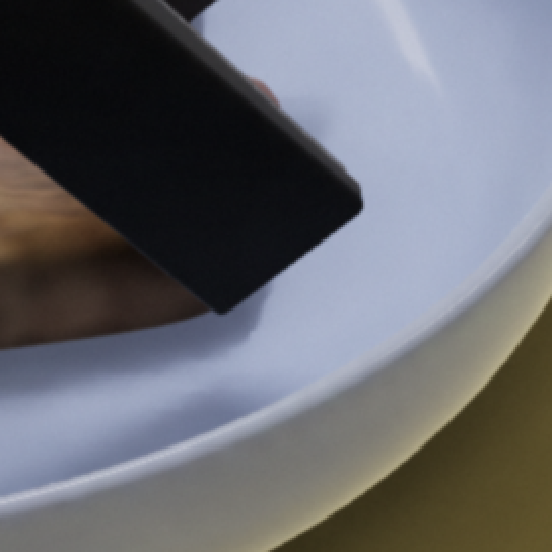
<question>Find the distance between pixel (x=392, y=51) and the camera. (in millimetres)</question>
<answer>Estimated at 634 millimeters.</answer>
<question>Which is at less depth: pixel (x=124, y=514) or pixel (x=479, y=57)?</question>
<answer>It looks like pixel (x=124, y=514) is nearer.</answer>
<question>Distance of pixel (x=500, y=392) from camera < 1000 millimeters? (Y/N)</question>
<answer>Y</answer>
